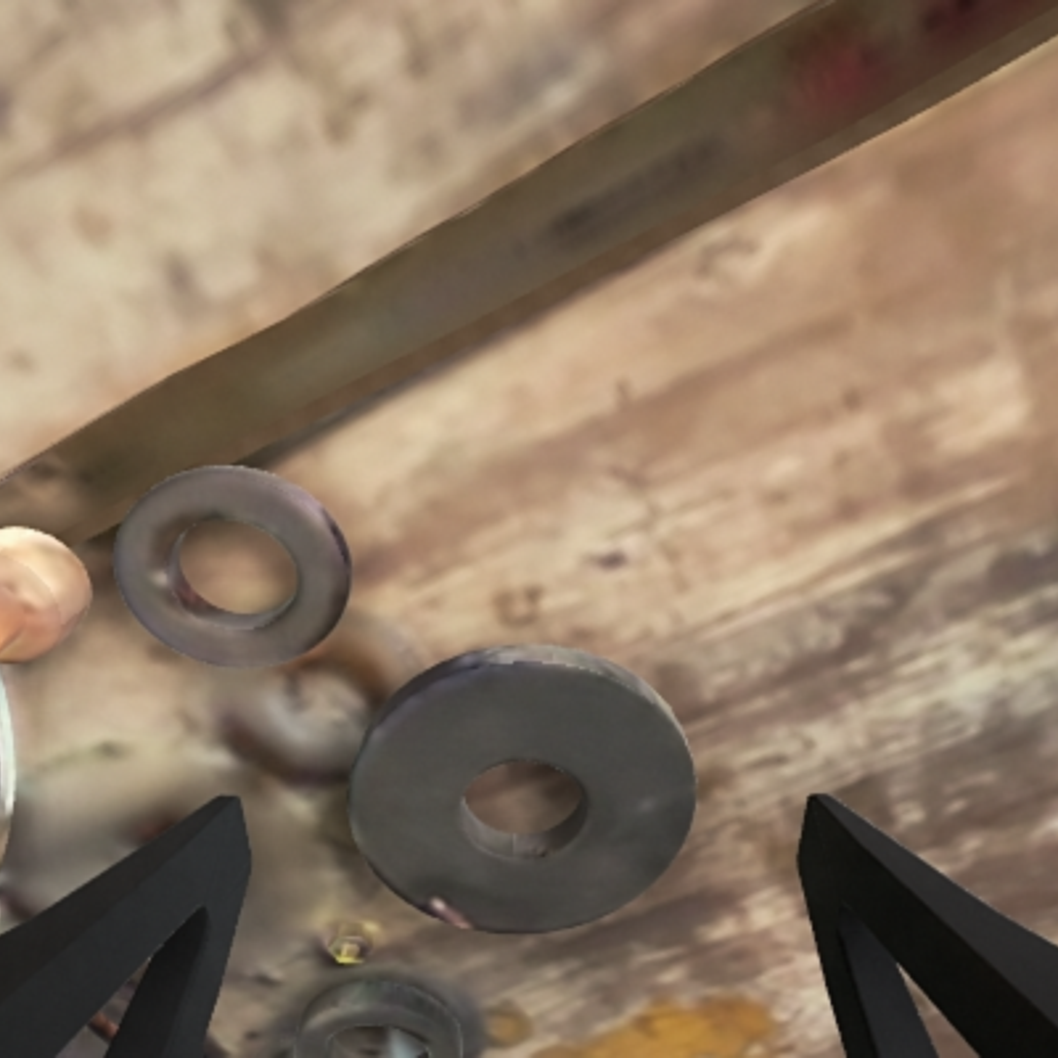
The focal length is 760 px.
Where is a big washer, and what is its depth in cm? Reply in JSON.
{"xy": [427, 728], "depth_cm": 11.1}
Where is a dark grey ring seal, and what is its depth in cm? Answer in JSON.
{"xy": [345, 1006], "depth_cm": 13.6}
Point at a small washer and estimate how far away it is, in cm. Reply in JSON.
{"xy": [305, 519], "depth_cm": 9.9}
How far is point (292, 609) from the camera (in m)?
0.104
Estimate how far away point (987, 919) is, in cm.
7.6
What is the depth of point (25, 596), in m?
0.097
